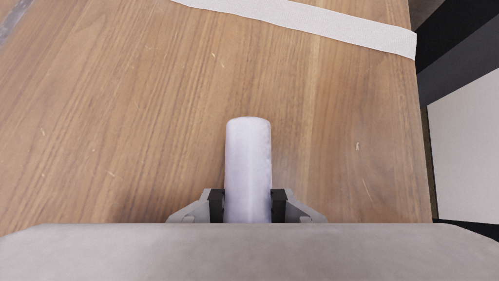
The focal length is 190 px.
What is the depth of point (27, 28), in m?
0.218
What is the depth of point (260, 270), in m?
0.061
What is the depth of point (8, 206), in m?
0.159
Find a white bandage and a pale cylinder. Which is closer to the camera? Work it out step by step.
White bandage: at (269, 11), depth: about 23.0 cm
Pale cylinder: at (254, 156), depth: about 12.8 cm
Depths: 12.8 < 23.0
Closer: pale cylinder
